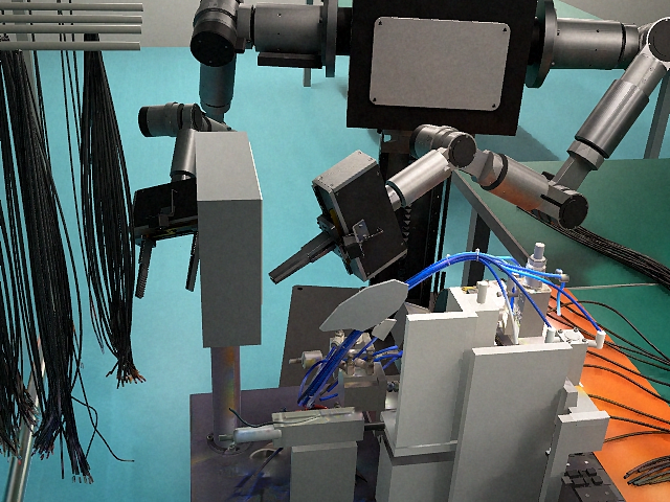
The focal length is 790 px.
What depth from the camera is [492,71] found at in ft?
4.209

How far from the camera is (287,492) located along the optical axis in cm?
106.5

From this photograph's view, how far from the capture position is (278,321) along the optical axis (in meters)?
2.417

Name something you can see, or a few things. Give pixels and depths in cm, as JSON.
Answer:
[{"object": "hanging black cable bundles", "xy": [99, 107], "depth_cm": 101.5}, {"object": "light grey machine", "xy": [443, 440], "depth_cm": 95.1}]

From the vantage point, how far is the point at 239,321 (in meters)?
0.924

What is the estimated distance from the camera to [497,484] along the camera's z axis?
0.981m

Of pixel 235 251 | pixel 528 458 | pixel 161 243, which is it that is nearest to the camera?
pixel 235 251

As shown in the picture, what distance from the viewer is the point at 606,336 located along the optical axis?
47.80 inches

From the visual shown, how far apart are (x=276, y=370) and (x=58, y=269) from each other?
4.016 feet

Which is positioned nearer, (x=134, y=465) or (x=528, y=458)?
(x=528, y=458)

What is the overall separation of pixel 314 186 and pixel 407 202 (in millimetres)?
138

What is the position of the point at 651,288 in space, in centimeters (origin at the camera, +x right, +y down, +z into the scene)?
(55.4, 6.5, 138.9)

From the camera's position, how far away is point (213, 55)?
51.94 inches

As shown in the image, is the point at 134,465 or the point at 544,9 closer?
the point at 544,9

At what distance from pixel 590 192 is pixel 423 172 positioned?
2.758 ft

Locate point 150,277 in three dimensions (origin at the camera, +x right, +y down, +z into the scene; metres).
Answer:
(-0.609, 0.088, 2.616)

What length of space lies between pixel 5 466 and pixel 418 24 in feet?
4.445

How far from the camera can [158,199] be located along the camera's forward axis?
1.280 m
